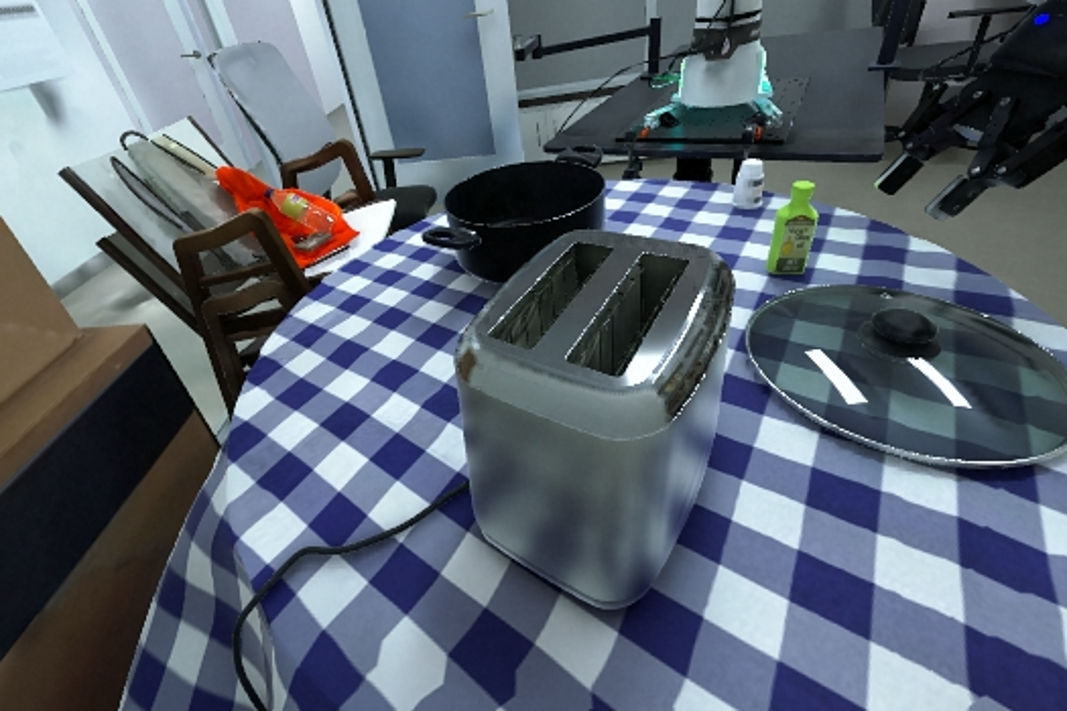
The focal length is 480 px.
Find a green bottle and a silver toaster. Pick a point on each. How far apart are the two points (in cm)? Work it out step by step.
Green bottle: pixel (795, 230), depth ≈ 58.2 cm
Silver toaster: pixel (600, 464), depth ≈ 26.8 cm
Gap across the image ≈ 36.6 cm
Depth gap = 58.2 - 26.8 = 31.4 cm
Distance = √(gap across the image² + depth gap²) = √(36.6² + 31.4²) = 48.2 cm
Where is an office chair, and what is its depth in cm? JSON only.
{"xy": [283, 106], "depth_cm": 181.9}
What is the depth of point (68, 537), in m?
0.623
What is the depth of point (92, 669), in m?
0.648
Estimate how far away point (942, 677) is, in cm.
28.0
